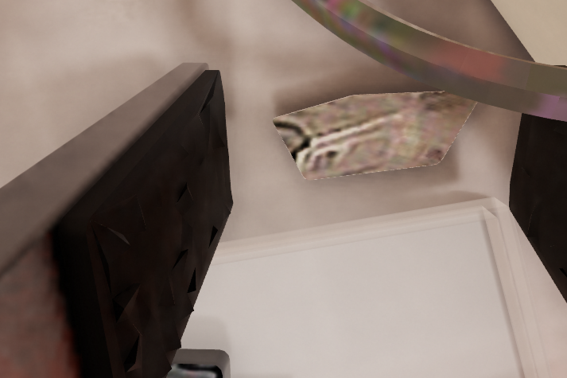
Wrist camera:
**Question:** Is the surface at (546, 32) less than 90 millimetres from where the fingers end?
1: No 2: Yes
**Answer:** 2

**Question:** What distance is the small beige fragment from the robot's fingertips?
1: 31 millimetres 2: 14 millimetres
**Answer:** 2

